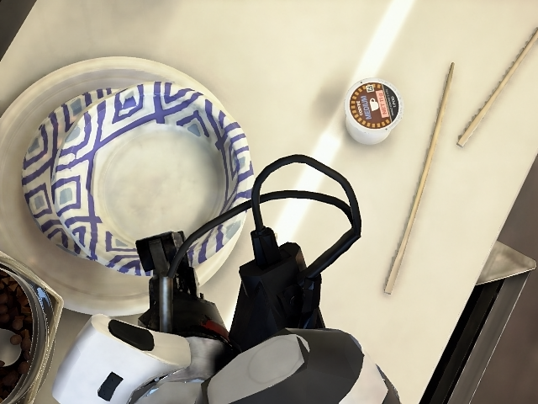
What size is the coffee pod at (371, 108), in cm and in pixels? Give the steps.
Real span ≈ 5.8 cm
Edge pixels: (348, 132), (394, 85)
Span in pixels = sqrt((394 - 348)^2 + (132 - 85)^2) = 66 px
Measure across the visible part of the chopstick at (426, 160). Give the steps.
Real span ≈ 20.6 cm
Edge pixels: (387, 293), (453, 73)
Span in pixels = sqrt((453 - 387)^2 + (293 - 73)^2) = 230 px
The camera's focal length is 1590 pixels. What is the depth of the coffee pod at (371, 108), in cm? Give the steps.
Distance from the camera = focal length * real span / span in pixels = 1590 * 5.8 / 66 = 139.7 cm
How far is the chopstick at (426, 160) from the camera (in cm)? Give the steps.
Distance from the camera = focal length * real span / span in pixels = 1590 * 20.6 / 230 = 142.4 cm
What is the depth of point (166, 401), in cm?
99.2
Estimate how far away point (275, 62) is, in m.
1.391
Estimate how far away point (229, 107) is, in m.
1.377
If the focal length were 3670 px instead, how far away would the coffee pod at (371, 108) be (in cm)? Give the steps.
Distance from the camera = focal length * real span / span in pixels = 3670 * 5.8 / 66 = 322.5 cm
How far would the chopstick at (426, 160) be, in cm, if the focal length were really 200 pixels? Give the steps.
Distance from the camera = focal length * real span / span in pixels = 200 * 20.6 / 230 = 17.9 cm
